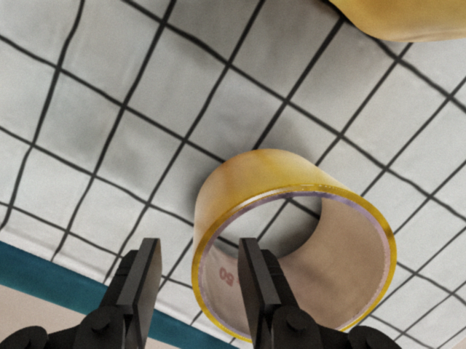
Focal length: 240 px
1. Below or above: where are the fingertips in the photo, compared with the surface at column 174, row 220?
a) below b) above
a
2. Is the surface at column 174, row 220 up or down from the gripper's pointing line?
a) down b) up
a
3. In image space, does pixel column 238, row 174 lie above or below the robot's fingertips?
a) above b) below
a
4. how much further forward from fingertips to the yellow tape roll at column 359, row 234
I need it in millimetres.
12 mm
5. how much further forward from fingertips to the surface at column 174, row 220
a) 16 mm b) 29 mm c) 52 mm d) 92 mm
c
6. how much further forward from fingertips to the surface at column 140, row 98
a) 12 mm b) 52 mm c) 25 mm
b
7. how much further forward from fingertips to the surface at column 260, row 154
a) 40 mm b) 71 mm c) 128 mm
a
